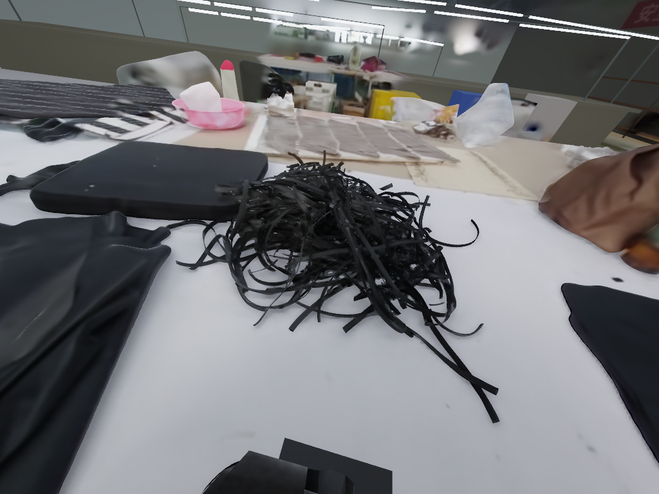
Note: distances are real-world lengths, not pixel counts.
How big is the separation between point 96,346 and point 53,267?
0.561ft

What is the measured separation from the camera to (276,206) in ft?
1.42

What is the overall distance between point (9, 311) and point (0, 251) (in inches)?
5.55

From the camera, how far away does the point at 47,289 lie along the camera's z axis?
0.29 m

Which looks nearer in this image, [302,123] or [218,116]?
[218,116]

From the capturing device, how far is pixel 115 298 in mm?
286

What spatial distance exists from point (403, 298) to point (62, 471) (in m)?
0.39

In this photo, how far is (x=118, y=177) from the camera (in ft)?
1.70

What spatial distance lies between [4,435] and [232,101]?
121.7 cm

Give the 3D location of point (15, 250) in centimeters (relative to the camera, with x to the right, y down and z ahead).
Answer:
(-47.2, 0.5, 33.4)

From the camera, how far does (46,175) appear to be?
53.4 cm

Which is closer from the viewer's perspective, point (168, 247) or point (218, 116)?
point (168, 247)

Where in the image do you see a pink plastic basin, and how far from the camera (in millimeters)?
(205, 118), 871 millimeters

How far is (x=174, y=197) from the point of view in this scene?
0.48 metres

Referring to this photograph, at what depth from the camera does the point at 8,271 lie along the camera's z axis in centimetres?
30.2

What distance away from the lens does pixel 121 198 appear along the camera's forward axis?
45.9 cm

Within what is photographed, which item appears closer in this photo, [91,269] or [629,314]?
[91,269]

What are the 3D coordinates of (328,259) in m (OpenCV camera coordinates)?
(-0.002, 0.024, 0.424)
